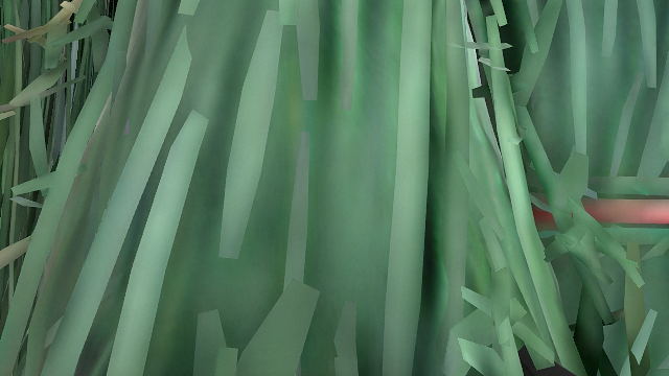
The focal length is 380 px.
Operator: Say the depth of the spot at pixel (421, 210). Roughly is fine. Tell me briefly.
Robot: About 6 centimetres from the camera.
Operator: So how far away from us is the spot at pixel (503, 99) in this picture? Roughly is fine. Tell me briefly.
Robot: Looks like 8 centimetres.
Operator: Camera distance of the spot at pixel (636, 106)? Roughly is fine. Tell me briefly.
Robot: Looks like 10 centimetres.
Operator: How much distance lies between the spot at pixel (420, 89) and the spot at pixel (636, 106), point to point? Roughly is fine. Answer in a sentence.
Robot: It's about 8 centimetres.
Operator: From this vantage point, how far off is the spot at pixel (121, 141)? Roughly is fine. Tell me briefly.
Robot: Estimated at 7 centimetres.
Operator: From this vantage point, how far off is the spot at pixel (508, 259)? Roughly is fine. Tell me briefly.
Robot: Approximately 9 centimetres.
Operator: Give me the depth of the spot at pixel (167, 292). Roughly is fine. Answer in a sentence.
Robot: The depth is 6 centimetres.
Operator: Can you tell how far the spot at pixel (420, 89) is from the camera? Roughly is fine. Answer in a sentence.
Robot: The depth is 7 centimetres.
